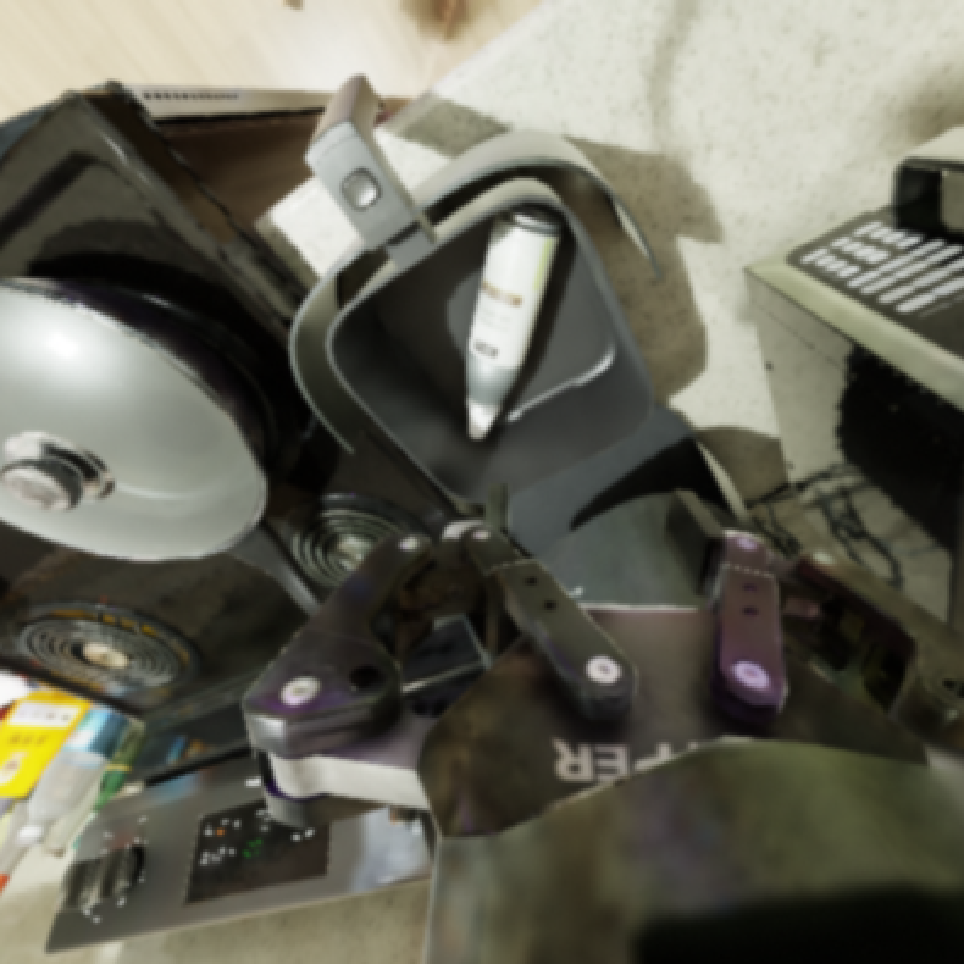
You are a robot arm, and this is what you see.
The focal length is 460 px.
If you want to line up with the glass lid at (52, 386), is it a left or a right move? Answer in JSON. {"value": "left"}
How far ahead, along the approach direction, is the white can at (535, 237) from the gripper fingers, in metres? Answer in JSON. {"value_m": 0.234}
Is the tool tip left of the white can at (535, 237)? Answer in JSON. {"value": false}
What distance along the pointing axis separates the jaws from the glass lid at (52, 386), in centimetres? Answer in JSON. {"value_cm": 16.2}
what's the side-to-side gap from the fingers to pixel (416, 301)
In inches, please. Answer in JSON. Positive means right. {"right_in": -4.7}
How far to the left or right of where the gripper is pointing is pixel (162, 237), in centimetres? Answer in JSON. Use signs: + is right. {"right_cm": -28.9}
